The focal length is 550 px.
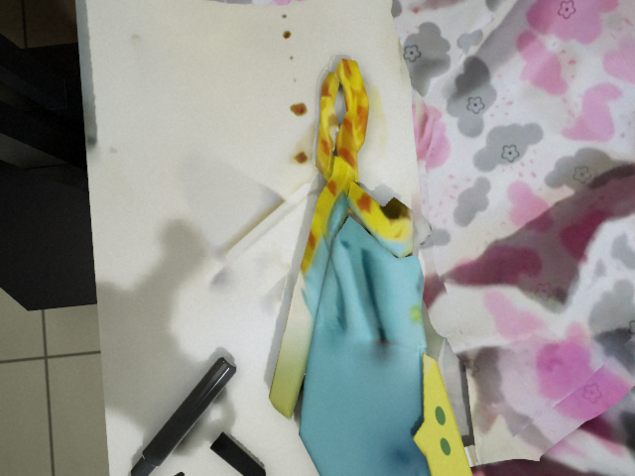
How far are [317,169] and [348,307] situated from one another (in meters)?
0.123

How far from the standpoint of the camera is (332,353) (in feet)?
1.467

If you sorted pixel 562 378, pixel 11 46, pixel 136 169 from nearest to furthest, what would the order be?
pixel 562 378, pixel 136 169, pixel 11 46

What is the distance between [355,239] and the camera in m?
0.453

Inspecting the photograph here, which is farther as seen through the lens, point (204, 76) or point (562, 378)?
point (204, 76)

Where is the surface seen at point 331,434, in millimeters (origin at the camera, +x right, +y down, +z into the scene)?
(12, 158, 442)

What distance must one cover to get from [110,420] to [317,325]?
0.194m

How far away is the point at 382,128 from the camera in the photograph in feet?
1.578

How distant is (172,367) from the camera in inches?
18.49

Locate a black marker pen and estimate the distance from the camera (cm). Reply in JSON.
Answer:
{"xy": [199, 404], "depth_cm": 44.9}

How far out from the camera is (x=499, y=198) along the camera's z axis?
0.471m

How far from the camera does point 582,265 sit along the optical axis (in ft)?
1.506

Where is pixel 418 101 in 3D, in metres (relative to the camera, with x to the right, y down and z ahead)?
(0.088, -0.119, 0.481)

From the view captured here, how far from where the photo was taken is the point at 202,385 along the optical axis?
450 millimetres

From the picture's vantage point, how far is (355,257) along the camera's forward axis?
45.2cm

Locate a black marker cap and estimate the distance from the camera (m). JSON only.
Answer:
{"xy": [228, 452], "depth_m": 0.449}

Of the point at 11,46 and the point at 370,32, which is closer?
the point at 370,32

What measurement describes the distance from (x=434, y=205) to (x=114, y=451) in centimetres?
34.2

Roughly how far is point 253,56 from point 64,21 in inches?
51.20
